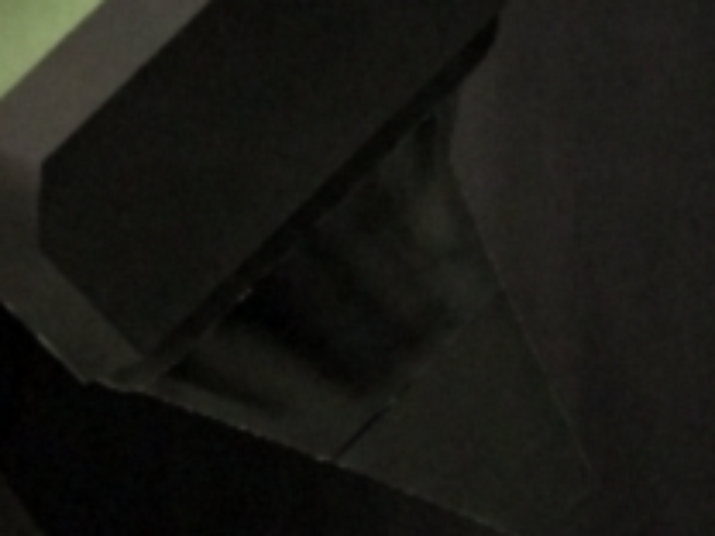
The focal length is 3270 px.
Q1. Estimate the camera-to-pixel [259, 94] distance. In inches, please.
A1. 12.5 inches.

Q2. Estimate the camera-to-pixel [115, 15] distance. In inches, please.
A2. 12.3 inches.

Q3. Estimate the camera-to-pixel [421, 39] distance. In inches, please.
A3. 12.6 inches.

